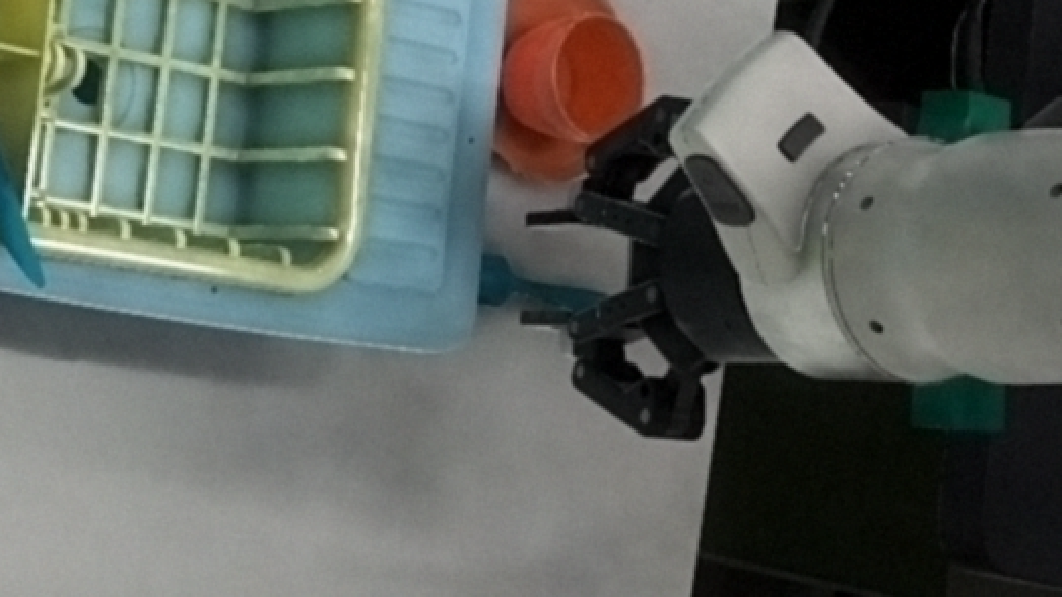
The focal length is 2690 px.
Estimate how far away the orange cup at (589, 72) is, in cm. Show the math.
Physical size ≈ 6.5 cm
Opposite edges: (511, 112), (639, 48)
Apparent size = sqrt((639 - 511)^2 + (112 - 48)^2) = 143 px
Depth = focal length * physical size / apparent size = 2690 * 6.5 / 143 = 122.3 cm
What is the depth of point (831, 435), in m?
2.04
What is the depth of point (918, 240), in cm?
91.0
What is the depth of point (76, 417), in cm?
107.3
